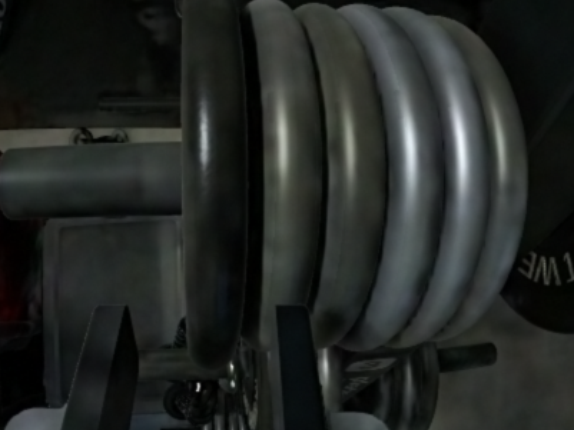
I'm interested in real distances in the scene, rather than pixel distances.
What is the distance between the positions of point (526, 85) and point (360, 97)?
0.057 m

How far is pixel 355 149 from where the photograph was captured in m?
0.110

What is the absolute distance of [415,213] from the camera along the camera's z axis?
0.113 m

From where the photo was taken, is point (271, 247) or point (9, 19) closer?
point (271, 247)

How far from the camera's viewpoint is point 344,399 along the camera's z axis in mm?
431

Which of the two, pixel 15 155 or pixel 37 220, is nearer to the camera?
pixel 15 155

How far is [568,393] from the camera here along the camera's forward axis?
1.303m

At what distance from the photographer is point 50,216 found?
14.6cm

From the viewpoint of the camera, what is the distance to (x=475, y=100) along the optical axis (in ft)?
0.385

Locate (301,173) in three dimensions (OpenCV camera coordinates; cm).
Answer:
(0.3, -0.9, 10.7)

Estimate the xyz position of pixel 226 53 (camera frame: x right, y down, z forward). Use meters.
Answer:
(-0.013, -0.036, 0.102)

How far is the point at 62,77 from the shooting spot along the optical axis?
1.191 m

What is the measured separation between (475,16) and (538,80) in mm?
1661

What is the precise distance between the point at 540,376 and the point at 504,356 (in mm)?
169

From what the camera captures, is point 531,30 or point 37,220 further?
point 37,220

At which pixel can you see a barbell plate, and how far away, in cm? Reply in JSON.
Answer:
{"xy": [221, 129], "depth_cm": 9.7}

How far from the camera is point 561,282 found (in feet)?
0.597

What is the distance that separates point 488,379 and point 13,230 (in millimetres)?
1305
